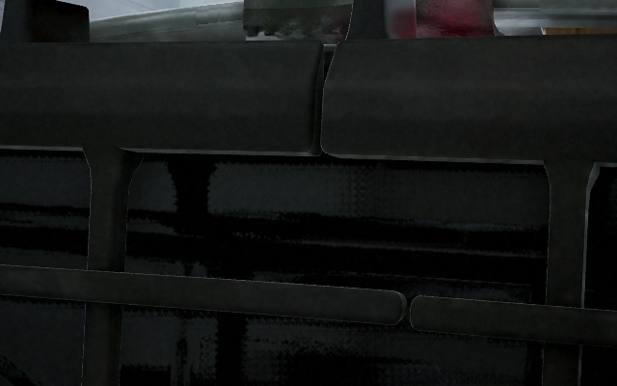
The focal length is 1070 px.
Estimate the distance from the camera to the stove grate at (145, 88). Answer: 33.7 centimeters.
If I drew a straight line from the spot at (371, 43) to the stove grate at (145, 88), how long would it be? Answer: 7.4 centimeters.
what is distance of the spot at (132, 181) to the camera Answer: 38.1 centimeters.
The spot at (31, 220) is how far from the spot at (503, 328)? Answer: 19.0 centimeters.
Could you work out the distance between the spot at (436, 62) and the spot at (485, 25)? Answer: 15.9 centimeters.
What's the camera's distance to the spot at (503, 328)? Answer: 29.5 centimeters.
